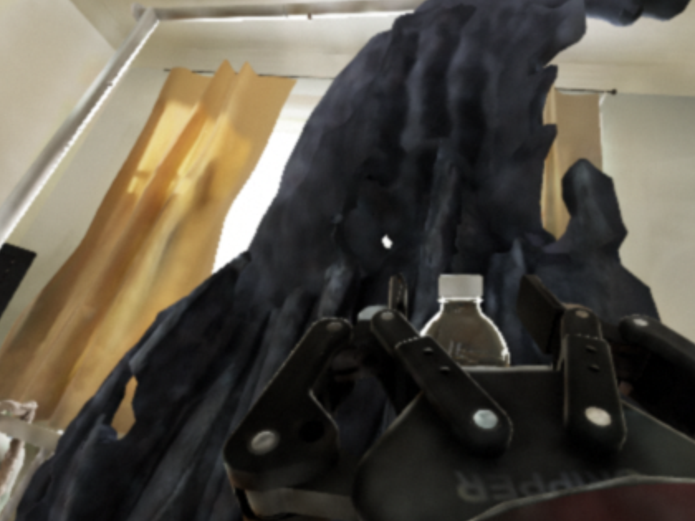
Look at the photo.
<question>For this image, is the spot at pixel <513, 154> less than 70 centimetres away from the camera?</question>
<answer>Yep</answer>
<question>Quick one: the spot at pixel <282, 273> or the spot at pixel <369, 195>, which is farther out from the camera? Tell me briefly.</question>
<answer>The spot at pixel <282, 273>, by depth.</answer>
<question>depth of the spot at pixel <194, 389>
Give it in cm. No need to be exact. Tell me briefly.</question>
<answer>It's about 37 centimetres away.</answer>
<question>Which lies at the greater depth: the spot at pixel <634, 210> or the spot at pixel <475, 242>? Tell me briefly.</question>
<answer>My answer is the spot at pixel <634, 210>.</answer>
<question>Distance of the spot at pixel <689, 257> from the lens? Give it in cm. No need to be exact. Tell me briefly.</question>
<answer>That's 106 centimetres.</answer>
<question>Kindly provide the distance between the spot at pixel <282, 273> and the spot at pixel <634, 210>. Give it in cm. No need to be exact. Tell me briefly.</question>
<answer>Just about 146 centimetres.</answer>
